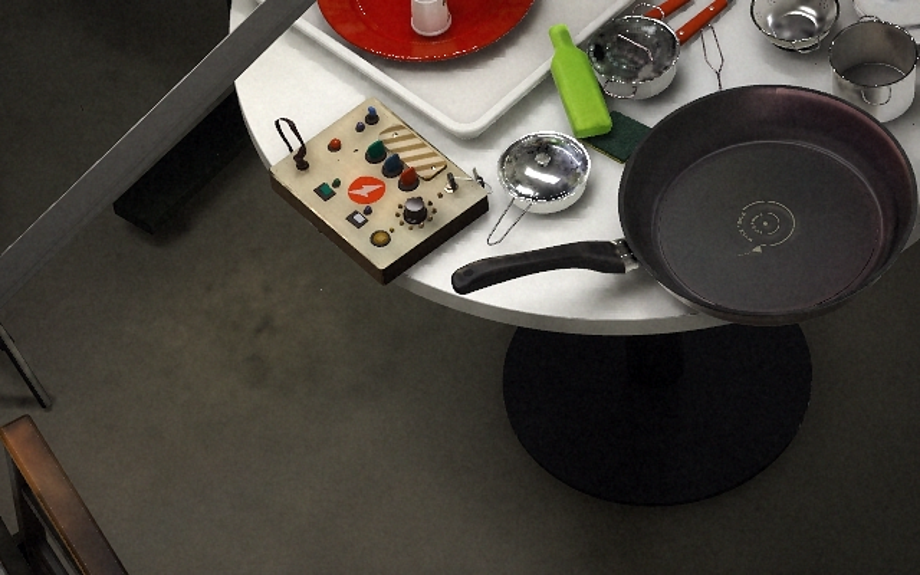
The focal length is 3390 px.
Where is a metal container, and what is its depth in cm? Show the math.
Position in the image: (867, 63)
Opposite edges: (832, 41), (914, 87)
Apparent size = sqrt((914 - 832)**2 + (87 - 41)**2) = 94 px
Physical size ~ 10.1 cm
Depth = focal length * physical size / apparent size = 3390 * 10.1 / 94 = 364.2 cm
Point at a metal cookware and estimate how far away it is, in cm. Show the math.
Position in the image: (555, 173)
Opposite edges: (499, 166), (587, 166)
Apparent size = 587 - 499 = 88 px
Physical size ~ 9.5 cm
Depth = focal length * physical size / apparent size = 3390 * 9.5 / 88 = 366.0 cm
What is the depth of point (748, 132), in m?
3.667
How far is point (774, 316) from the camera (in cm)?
345.8
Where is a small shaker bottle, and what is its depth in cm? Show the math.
Position in the image: (434, 22)
Opposite edges: (411, 17), (451, 17)
Apparent size = 451 - 411 = 40 px
Physical size ~ 4.5 cm
Depth = focal length * physical size / apparent size = 3390 * 4.5 / 40 = 381.4 cm
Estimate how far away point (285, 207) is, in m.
4.618
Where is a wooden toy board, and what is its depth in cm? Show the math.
Position in the image: (388, 193)
Opposite edges: (323, 232), (413, 129)
Apparent size = sqrt((413 - 323)**2 + (232 - 129)**2) = 137 px
Physical size ~ 15.5 cm
Depth = focal length * physical size / apparent size = 3390 * 15.5 / 137 = 383.5 cm
